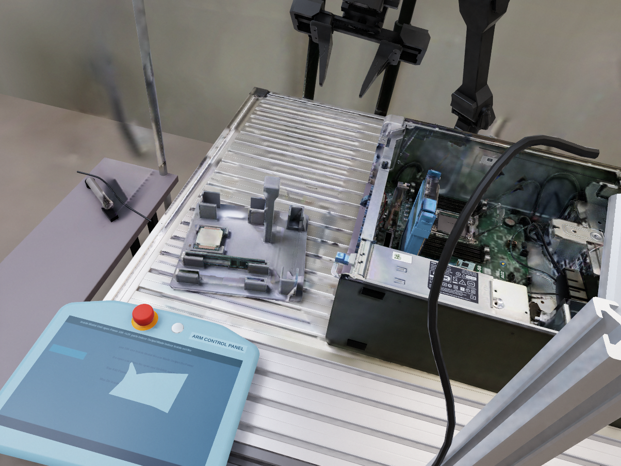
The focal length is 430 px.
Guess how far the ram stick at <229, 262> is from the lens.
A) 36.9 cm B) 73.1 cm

B

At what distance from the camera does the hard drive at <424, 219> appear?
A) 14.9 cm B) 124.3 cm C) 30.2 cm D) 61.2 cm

D

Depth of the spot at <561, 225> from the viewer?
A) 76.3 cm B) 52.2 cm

A

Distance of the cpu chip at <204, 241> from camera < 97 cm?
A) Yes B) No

A

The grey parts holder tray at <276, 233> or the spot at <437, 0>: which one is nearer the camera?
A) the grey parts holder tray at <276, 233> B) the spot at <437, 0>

A

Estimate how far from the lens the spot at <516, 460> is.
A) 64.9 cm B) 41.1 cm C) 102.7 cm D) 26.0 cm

D

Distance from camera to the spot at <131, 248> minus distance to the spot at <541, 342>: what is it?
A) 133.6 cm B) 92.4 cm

B

